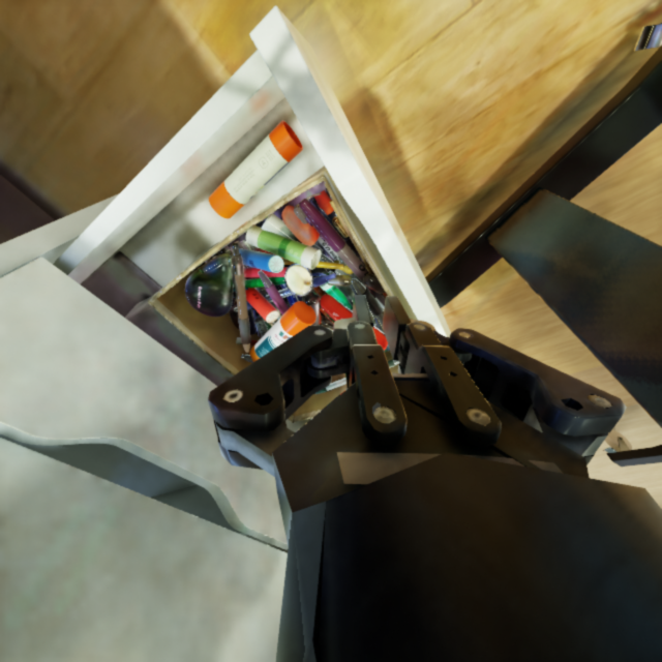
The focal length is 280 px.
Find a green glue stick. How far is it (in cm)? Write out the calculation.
Pixel: (263, 241)
Edges: (246, 234), (319, 260)
Apparent size = sqrt((319 - 246)**2 + (260 - 234)**2) = 77 px
Actual size ~ 7.6 cm
Depth = focal length * actual size / apparent size = 280 * 7.6 / 77 = 27.6 cm
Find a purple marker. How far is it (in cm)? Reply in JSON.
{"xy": [352, 262], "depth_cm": 26.0}
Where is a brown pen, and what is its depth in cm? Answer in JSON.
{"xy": [237, 270], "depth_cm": 25.9}
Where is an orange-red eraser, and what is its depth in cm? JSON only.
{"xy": [294, 222], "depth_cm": 25.6}
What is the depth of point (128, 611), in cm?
17.1
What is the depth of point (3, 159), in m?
0.598
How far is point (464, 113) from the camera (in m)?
0.506
